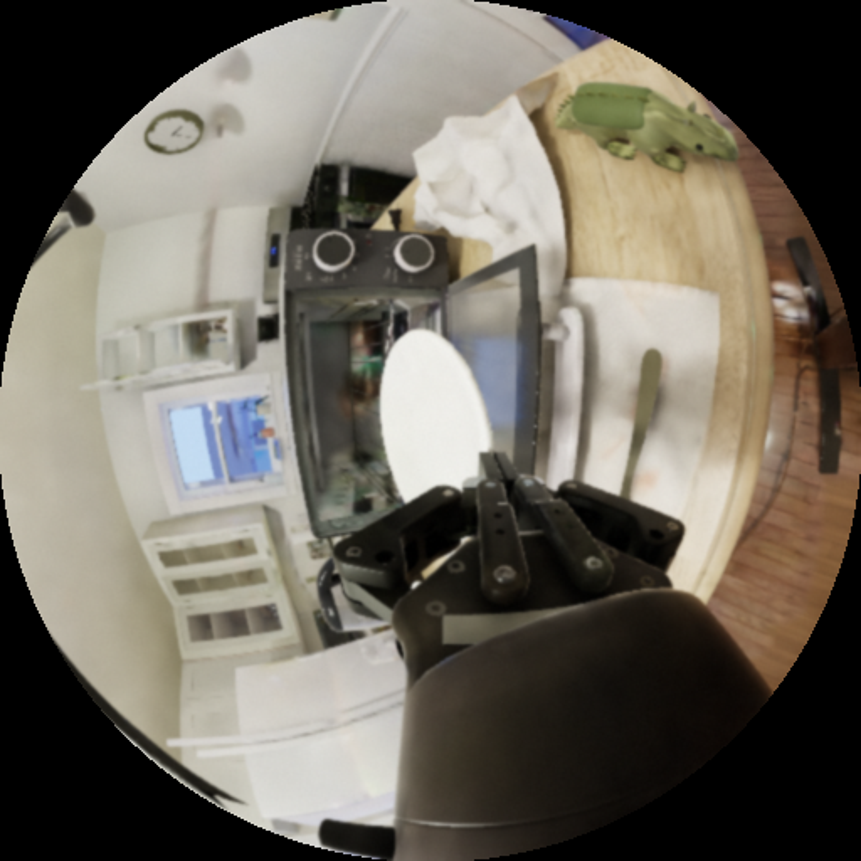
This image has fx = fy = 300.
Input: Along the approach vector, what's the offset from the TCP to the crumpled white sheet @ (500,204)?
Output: 12 cm.
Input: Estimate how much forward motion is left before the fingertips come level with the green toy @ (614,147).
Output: 3 cm.
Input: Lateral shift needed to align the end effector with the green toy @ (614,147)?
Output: Right 10 cm.
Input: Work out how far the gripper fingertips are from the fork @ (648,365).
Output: 13 cm.
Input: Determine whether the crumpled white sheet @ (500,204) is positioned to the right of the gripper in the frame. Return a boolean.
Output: True
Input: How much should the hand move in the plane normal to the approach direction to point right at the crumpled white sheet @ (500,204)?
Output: Right 3 cm / up 21 cm.
